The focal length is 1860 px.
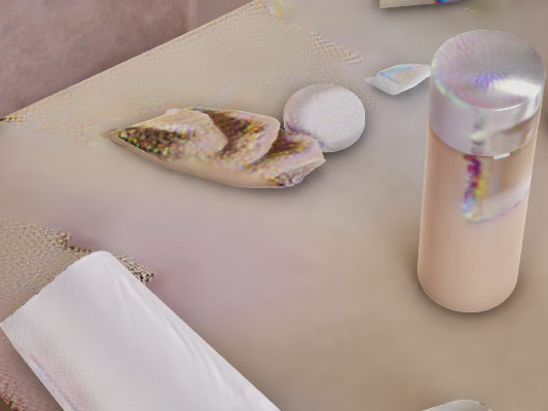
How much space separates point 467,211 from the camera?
1.128 meters

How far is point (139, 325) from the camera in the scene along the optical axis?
115.0 cm

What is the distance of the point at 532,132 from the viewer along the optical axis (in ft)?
3.582

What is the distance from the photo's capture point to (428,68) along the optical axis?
1.325m

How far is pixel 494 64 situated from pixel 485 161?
0.058 m

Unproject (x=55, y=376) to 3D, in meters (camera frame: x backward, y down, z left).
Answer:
(-1.135, 0.105, 0.134)

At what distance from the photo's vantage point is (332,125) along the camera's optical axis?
129.9 centimetres

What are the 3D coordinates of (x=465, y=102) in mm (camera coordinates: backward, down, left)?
(-1062, -59, -109)

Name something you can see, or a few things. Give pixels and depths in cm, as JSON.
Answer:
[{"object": "cylindrical container", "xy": [453, 264], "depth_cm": 116.9}, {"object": "white cream pot", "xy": [334, 118], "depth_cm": 130.3}]

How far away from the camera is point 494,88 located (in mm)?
1069

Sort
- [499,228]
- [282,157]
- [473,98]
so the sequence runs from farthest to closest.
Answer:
[282,157], [499,228], [473,98]

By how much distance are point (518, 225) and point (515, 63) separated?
12.1 cm

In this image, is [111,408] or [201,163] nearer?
[111,408]

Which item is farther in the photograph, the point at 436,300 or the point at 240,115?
the point at 240,115

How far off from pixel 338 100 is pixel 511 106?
0.889 ft

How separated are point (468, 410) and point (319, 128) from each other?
27.1cm

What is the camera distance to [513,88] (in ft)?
3.507

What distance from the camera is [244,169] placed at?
1271 millimetres
